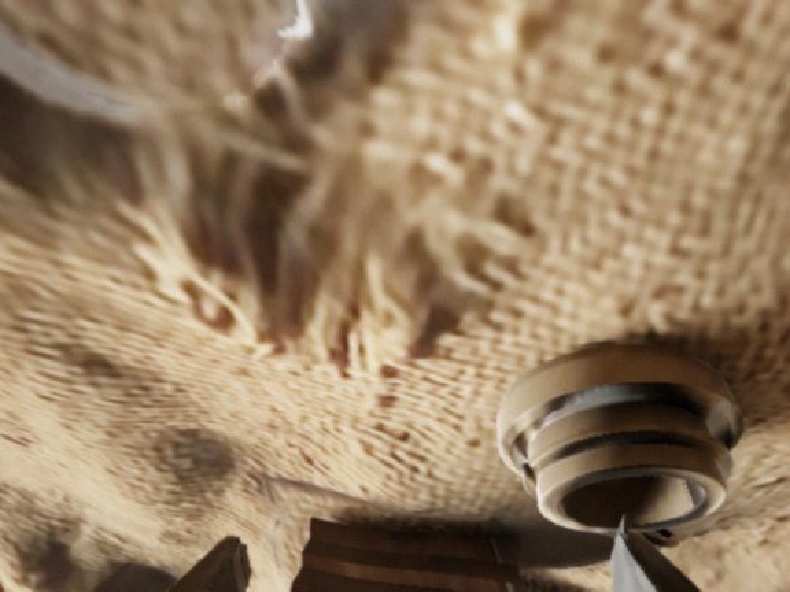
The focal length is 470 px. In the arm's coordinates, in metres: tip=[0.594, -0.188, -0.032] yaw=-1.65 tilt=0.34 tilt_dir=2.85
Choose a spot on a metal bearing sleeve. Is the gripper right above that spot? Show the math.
Metal bearing sleeve: at (567, 436)
Going straight down, the gripper lands at: (445, 393)
Gap right in the picture ≈ 0.026 m
Gap up in the picture ≈ 0.014 m (measured parallel to the ground, though from here the point appears below the landing spot)
Picture right, in the arm's axes = (cos(yaw), sin(yaw)) = (cos(-1.65), sin(-1.65)) = (-0.079, -0.997)
Picture up, in the arm's axes = (-sin(yaw), cos(yaw)) = (0.997, -0.079)
Move = gap right × picture right + gap up × picture up = 0.026 × (-0.079, -0.997) + 0.014 × (0.997, -0.079) = (0.012, -0.027) m
New position = tip + move = (0.594, -0.188) + (0.012, -0.027) = (0.606, -0.215) m
Distance to move = √(0.012² + (-0.027)²) = 0.030 m
Lined up (within 0.02 m)? 0.030 ≥ 0.02, so no
